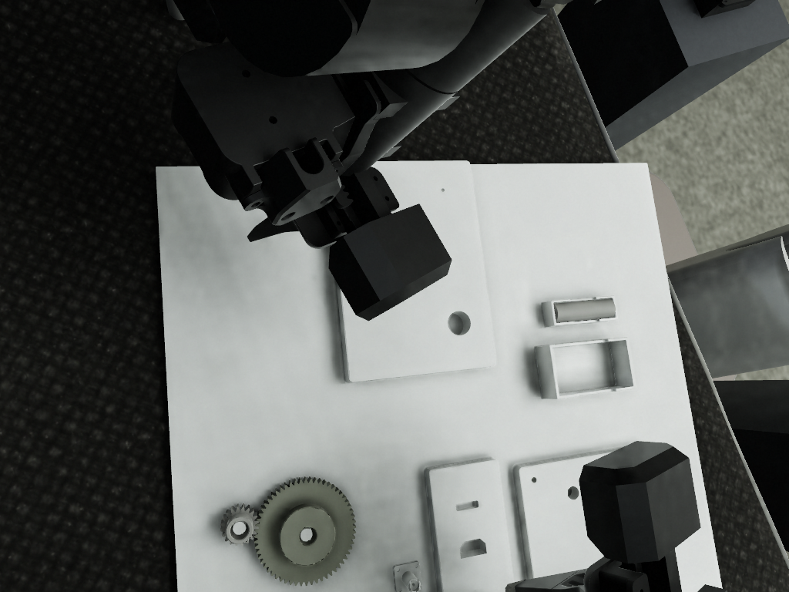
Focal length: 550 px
* **required jaw opening for the large grey gear located at (334,521):** 62 millimeters
* **camera-nearest of the long cylinder and the large grey gear located at (334,521):** the large grey gear
